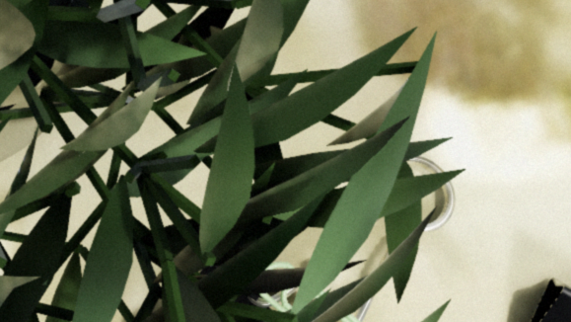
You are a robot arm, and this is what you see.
Compare the point at [433, 215] with the point at [267, 10]: which one is closer to the camera? Reply in plain English.
Closer: the point at [267, 10]

Give me the range from the camera to the point at [271, 197]. Use cm. Reply in plain English.
15.8 cm or so.

Hey, which is nearer the camera, the point at [261, 141] or the point at [200, 34]? Reply in plain English.
Pretty sure it's the point at [261, 141].

How far back from the lens is the point at [103, 118] in cm? Reply in plain English.
About 14.6 cm from the camera.

How far back from the lens is the point at [282, 173] in cm? Reply in plain English.
The depth is 17.8 cm.

need distance the point at [267, 10] to the point at [433, 215]
Use cm. Reply in plain English.
Approximately 18.8 cm.

How far is it from the point at [282, 173] over to the point at [200, 34] in cm? Reply in plain English.
That's roughly 3.6 cm.

